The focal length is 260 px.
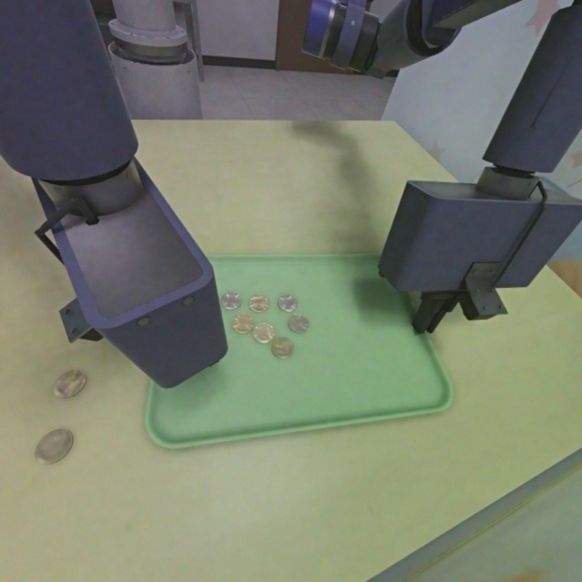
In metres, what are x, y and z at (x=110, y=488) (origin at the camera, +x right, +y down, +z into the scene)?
(-0.135, 0.147, 0.195)

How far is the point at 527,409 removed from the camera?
0.278 m

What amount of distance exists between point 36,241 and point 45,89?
12.96 inches

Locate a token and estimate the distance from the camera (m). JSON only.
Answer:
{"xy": [266, 330], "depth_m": 0.281}

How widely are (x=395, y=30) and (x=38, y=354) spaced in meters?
0.491

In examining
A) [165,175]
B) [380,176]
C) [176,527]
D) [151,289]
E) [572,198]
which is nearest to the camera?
[151,289]

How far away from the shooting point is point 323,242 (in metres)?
0.380

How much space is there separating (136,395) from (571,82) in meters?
0.381

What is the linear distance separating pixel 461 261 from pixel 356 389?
152 mm

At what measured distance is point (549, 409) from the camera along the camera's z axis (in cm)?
28.2

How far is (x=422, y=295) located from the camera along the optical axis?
11.42 inches

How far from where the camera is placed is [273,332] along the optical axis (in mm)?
282

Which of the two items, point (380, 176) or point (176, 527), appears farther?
point (380, 176)

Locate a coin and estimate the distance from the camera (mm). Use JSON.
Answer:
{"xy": [62, 390], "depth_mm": 224}

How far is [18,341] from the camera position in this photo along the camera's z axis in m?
0.244

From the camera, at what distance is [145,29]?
46.7cm

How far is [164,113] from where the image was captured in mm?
551

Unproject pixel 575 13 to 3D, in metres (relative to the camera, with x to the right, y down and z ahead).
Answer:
(0.158, -0.154, 0.145)

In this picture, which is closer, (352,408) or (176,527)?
(176,527)

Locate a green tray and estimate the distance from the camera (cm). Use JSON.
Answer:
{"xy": [357, 342], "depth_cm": 29.1}
